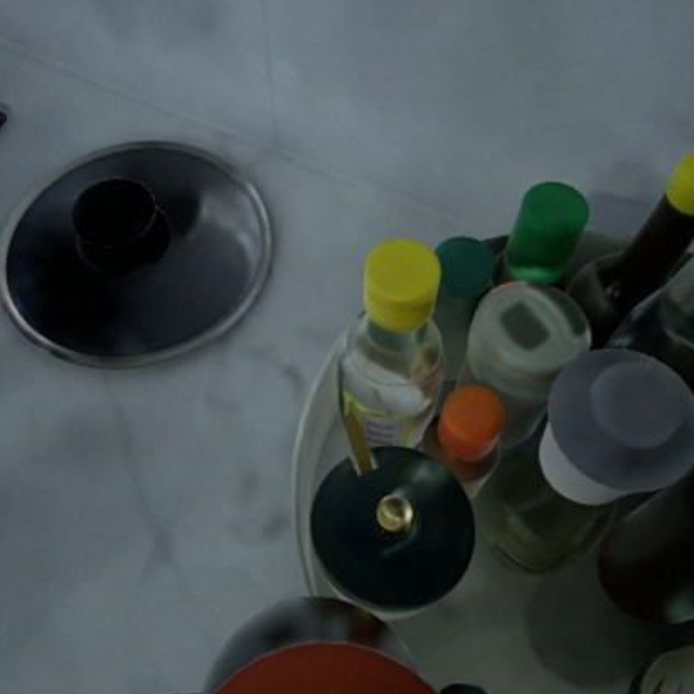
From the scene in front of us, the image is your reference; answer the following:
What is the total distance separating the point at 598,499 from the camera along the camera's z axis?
295mm

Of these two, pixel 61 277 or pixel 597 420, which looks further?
pixel 61 277

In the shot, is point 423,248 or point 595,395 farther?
point 423,248

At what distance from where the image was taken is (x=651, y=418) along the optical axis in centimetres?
25.7

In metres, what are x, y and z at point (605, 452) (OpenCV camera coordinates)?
(0.090, 0.037, 0.262)

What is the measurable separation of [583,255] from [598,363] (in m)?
0.173

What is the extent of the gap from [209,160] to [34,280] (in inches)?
6.06

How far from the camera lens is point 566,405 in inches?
10.66

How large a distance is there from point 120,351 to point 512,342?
257mm

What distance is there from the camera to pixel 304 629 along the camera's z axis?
140 mm

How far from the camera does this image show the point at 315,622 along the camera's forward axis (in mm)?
144

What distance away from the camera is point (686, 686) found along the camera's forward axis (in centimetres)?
30.3

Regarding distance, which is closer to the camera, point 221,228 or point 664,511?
point 664,511

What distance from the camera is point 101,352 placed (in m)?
0.469

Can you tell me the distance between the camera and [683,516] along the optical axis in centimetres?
29.4

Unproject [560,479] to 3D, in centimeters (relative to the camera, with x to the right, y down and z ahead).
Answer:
(8.5, 5.3, 29.7)

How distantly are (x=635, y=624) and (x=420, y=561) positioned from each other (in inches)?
5.65
